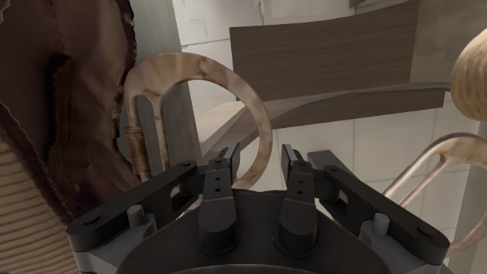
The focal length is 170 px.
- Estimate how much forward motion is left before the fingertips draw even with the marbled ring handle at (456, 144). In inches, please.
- 1 in.
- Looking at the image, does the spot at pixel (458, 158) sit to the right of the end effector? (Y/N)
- Y.
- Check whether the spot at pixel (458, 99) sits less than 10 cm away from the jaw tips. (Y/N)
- N.
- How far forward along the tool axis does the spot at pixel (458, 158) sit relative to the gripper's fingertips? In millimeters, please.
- 22 mm.
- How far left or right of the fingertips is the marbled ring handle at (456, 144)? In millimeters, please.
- Right by 198 mm.
